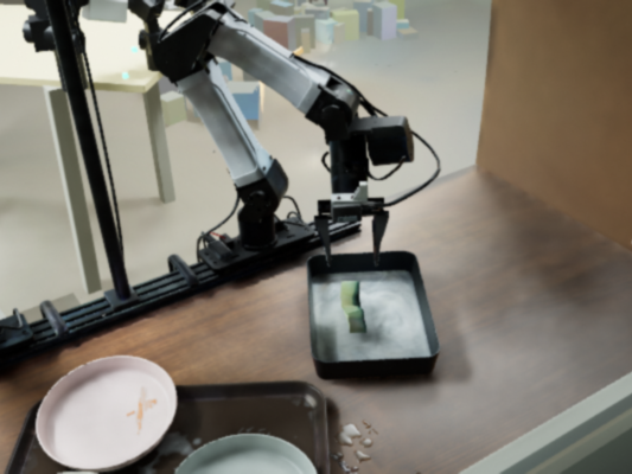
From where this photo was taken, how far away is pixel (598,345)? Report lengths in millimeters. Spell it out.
one thousand one hundred fifty-three millimetres
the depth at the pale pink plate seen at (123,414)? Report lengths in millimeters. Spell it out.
one thousand forty-six millimetres
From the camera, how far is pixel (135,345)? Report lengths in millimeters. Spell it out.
one thousand one hundred eighty-eight millimetres
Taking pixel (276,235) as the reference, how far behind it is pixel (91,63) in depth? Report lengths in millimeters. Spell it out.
nine hundred twenty-one millimetres
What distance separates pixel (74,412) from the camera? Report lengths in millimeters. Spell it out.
one thousand fifty-one millimetres
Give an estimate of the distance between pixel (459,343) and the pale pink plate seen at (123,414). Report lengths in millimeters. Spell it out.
four hundred ninety-eight millimetres
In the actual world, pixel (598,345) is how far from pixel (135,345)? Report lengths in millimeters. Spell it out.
six hundred ninety-eight millimetres
